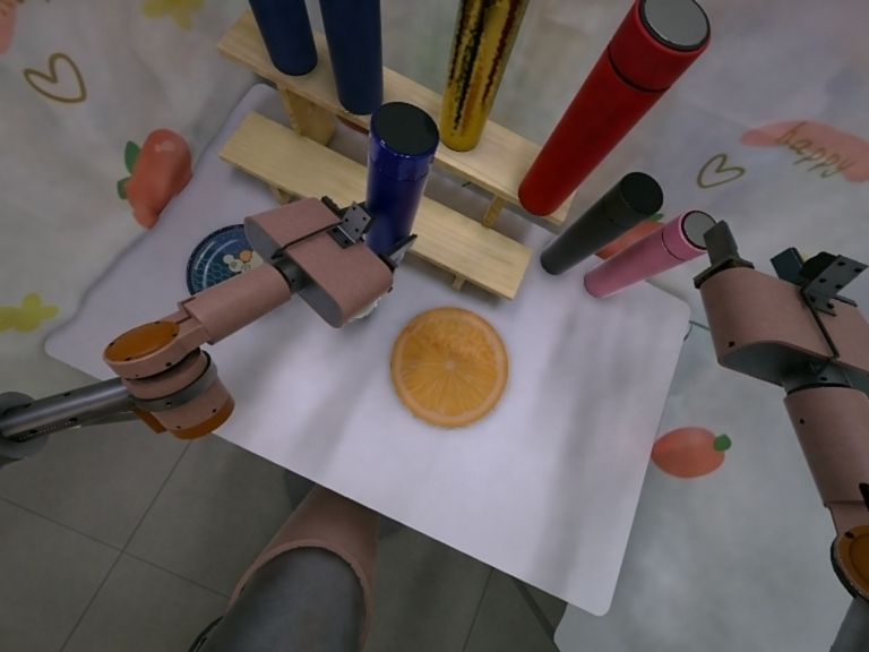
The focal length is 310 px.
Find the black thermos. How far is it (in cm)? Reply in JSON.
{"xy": [559, 258], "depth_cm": 56.7}
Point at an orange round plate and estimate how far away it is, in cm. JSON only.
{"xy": [450, 389], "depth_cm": 54.8}
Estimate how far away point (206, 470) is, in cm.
111.7
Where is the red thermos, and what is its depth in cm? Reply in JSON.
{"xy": [582, 137], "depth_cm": 31.2}
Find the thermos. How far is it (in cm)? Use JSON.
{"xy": [495, 24], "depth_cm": 28.8}
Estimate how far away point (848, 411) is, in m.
0.225
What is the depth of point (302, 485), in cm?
112.5
